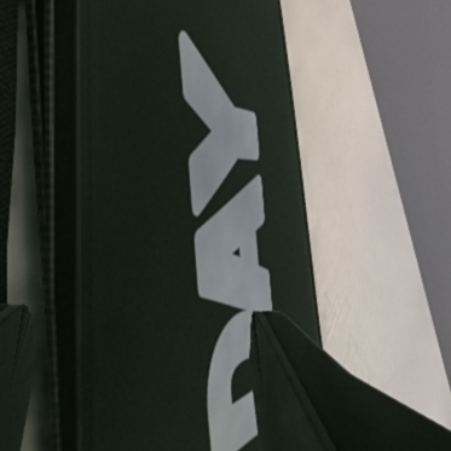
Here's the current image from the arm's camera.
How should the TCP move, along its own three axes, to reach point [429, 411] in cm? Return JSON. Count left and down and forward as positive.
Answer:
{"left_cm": -22.9, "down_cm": 17.3, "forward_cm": 34.0}
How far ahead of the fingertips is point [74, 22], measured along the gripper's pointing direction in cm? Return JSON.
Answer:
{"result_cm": 2.1}
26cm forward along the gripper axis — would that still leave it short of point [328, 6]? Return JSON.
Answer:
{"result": false}
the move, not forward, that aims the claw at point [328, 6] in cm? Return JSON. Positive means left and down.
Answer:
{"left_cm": -9.2, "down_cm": -12.1}
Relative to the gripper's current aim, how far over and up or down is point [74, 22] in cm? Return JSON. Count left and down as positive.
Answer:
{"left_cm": 1.6, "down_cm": -7.1}
